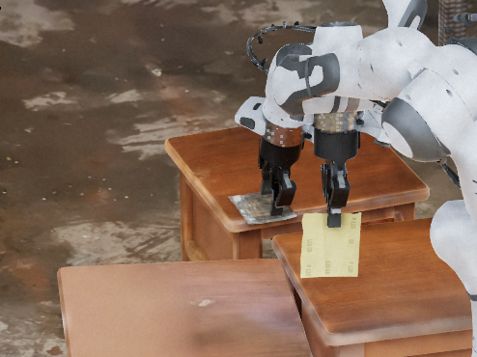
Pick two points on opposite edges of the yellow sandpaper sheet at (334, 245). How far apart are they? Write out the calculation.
Physical span ≈ 9.8 cm
Endpoints: (302, 245), (358, 245)
Span in pixels = 358 - 302 = 56 px
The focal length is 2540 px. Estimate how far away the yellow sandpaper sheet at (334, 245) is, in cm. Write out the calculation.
Distance from the camera = focal length × physical span / span in pixels = 2540 × 9.8 / 56 = 444.5 cm
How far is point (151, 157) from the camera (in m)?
6.123
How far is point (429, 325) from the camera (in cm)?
431.3
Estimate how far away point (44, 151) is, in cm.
615.7
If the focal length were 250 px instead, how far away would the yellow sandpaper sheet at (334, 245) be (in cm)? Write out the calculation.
Distance from the camera = focal length × physical span / span in pixels = 250 × 9.8 / 56 = 43.8 cm
